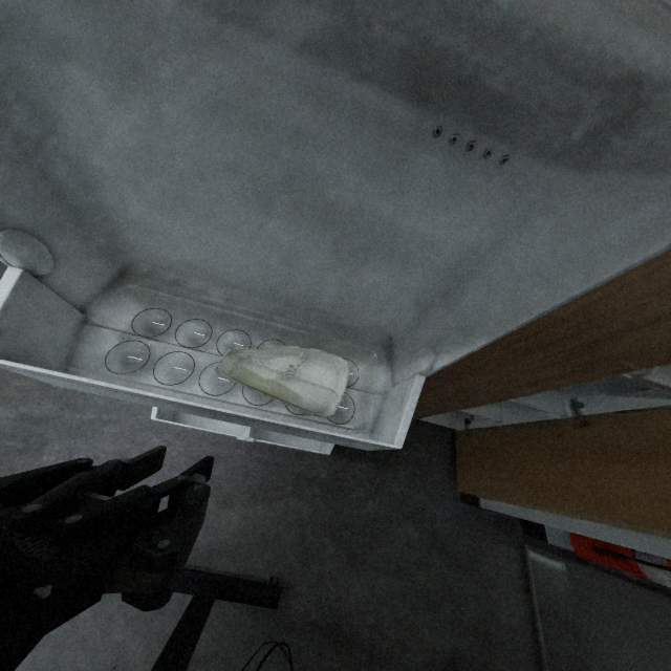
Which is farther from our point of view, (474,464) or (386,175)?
(474,464)

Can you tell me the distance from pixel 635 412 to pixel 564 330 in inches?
26.26

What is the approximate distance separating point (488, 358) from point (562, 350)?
0.533 ft

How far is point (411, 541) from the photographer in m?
1.276

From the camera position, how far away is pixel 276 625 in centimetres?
101.2

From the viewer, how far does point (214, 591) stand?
2.915 feet

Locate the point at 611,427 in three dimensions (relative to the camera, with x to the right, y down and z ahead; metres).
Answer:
(1.037, 0.344, 0.841)

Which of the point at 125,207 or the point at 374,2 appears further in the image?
the point at 125,207

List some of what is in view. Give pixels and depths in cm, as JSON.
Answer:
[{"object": "wooden cabinet door", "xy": [594, 459], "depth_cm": 85.7}, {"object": "translucent dish", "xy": [304, 387], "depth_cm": 29.1}]

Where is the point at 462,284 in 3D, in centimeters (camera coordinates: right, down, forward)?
(13.1, -5.2, 23.1)

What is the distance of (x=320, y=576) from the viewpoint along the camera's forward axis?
1.120 metres

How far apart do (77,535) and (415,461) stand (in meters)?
1.684

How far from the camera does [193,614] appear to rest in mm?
749

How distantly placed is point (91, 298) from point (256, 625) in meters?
1.514

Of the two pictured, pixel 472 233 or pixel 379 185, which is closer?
pixel 379 185

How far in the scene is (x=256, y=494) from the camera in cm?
120.3

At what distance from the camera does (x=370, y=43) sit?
12.4 cm

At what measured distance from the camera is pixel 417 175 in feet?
0.566
